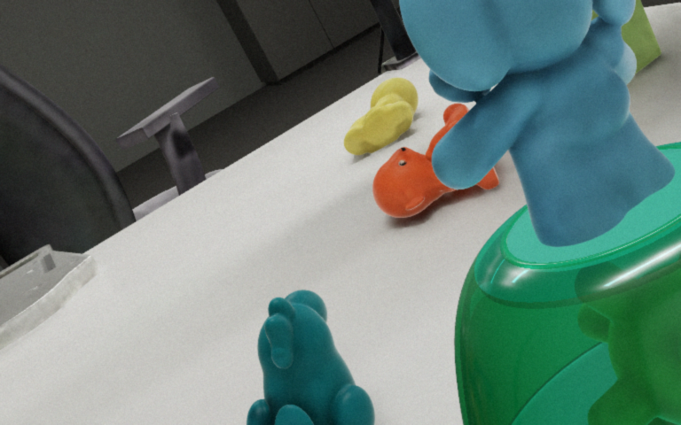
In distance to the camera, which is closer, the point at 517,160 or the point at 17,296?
the point at 517,160

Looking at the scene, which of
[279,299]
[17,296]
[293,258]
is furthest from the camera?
[17,296]

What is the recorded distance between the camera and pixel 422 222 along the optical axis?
0.60m

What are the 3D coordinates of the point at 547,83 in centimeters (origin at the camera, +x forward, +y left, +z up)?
(25.0, -5.5, 3.4)

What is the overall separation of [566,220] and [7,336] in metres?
0.70

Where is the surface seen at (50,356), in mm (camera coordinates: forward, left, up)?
(744, 228, -113)

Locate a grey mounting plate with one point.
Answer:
[50,276]

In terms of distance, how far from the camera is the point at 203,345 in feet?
1.94

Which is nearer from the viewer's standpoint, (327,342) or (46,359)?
(327,342)

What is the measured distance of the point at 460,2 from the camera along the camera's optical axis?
0.778 ft

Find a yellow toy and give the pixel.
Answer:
[391, 94]

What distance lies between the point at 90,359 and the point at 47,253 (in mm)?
404

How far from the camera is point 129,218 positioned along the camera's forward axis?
1.79 metres

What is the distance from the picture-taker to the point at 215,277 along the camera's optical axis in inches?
28.22

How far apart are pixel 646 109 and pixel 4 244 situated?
1.57 m

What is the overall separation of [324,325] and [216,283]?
32.3cm

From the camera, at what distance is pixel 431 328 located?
456 millimetres

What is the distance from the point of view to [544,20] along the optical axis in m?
0.24

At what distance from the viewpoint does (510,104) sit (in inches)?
9.87

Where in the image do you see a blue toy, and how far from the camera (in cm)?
(582, 149), 25.6 cm
